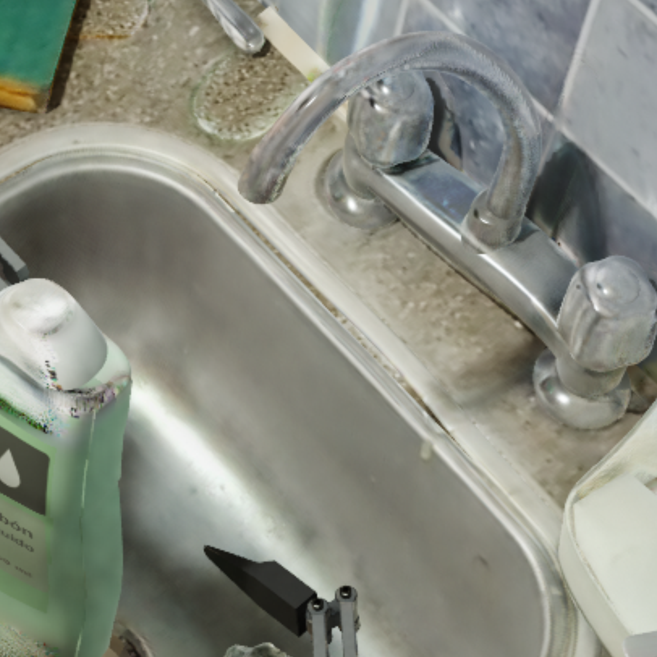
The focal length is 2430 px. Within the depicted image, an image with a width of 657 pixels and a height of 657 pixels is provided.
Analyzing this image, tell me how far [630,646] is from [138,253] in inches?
20.18

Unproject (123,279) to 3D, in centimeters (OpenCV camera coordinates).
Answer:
(-11.9, -2.9, 140.8)

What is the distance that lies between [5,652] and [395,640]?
1.006ft

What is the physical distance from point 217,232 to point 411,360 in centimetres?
13.3

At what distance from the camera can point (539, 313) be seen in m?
1.26

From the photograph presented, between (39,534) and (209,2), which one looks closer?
(39,534)

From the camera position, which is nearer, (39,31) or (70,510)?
(70,510)

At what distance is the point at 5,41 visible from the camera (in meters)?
1.34

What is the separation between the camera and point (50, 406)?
3.037 feet

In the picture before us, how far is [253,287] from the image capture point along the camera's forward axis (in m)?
1.33

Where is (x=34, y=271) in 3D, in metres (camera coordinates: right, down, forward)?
(-0.167, -0.033, 1.379)

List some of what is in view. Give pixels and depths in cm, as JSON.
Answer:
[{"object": "green soap bottle", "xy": [63, 591], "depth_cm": 104.9}, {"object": "tap knob", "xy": [620, 295], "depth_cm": 121.2}]

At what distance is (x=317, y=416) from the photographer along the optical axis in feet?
4.40

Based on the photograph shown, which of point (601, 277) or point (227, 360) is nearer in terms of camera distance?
point (601, 277)

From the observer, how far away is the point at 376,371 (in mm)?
1284

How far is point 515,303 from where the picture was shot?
1.27 meters

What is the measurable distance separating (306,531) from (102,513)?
1.312 feet

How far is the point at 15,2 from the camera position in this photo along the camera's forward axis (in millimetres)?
1359
